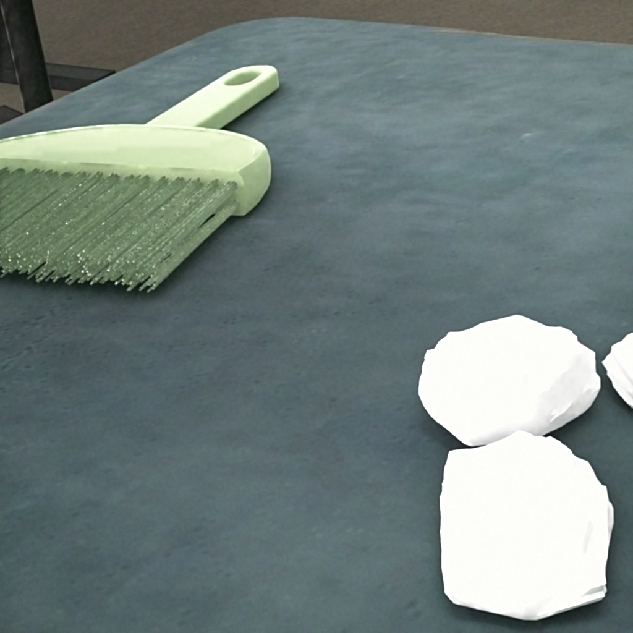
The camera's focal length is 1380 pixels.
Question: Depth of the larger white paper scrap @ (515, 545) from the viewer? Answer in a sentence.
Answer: It's 267 millimetres away.

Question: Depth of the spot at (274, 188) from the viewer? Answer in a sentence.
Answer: It's 488 millimetres away.

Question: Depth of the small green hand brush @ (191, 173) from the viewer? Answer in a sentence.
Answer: It's 469 millimetres away.

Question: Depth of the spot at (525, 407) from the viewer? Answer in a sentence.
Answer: It's 308 millimetres away.

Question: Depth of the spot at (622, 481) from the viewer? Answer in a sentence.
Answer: It's 306 millimetres away.

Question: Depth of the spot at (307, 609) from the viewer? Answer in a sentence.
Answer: It's 280 millimetres away.

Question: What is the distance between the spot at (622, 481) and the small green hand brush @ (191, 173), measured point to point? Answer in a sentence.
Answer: I get 214 millimetres.

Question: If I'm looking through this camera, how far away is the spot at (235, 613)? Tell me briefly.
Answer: Somewhere near 282 millimetres.

